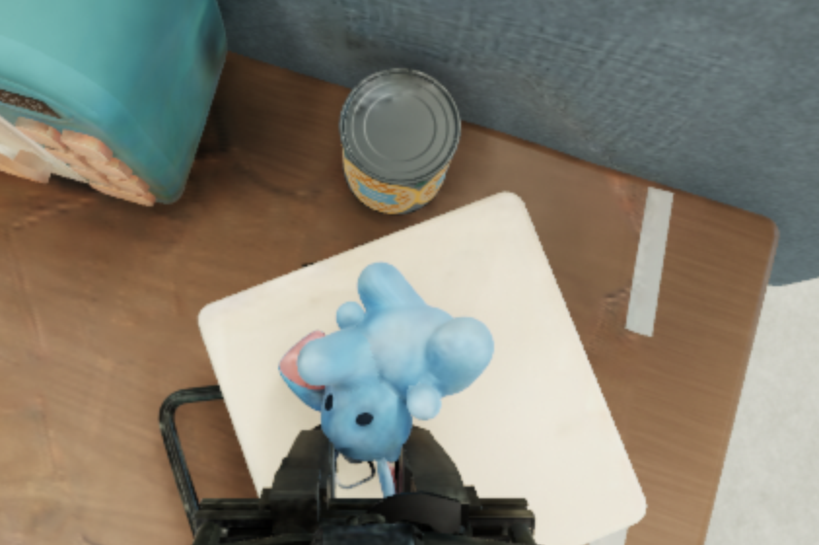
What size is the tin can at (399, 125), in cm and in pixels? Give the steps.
Physical span ~ 7.8 cm
Opposite edges: (399, 68), (399, 213)
Span in the image = 213 - 68 = 145 px
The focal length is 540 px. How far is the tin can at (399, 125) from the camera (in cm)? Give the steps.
Depth = focal length * physical span / span in the image = 540 * 7.8 / 145 = 29.0 cm
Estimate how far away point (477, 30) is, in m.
0.261
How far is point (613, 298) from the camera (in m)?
0.333
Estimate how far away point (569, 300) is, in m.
0.332
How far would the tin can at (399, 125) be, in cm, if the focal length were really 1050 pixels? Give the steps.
Depth = focal length * physical span / span in the image = 1050 * 7.8 / 145 = 56.5 cm
